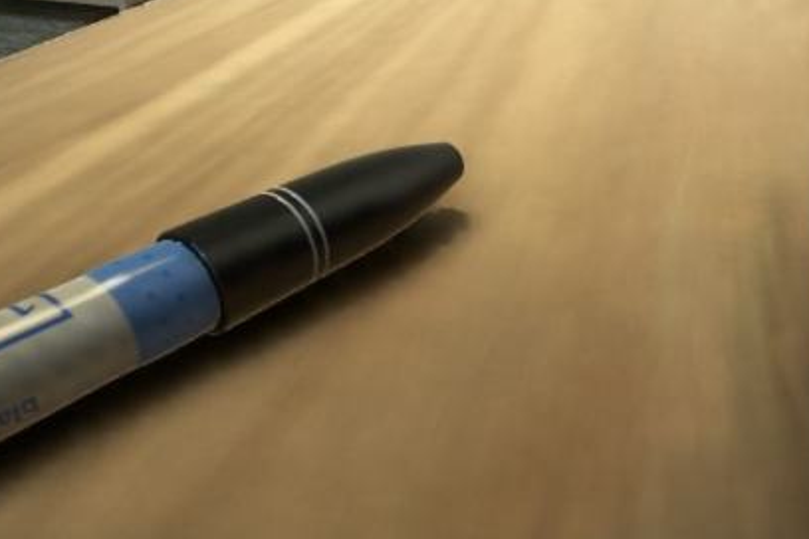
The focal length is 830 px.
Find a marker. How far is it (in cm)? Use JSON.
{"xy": [129, 300], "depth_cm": 9.1}
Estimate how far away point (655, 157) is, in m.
0.16
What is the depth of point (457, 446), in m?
0.09
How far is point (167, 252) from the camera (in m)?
0.10
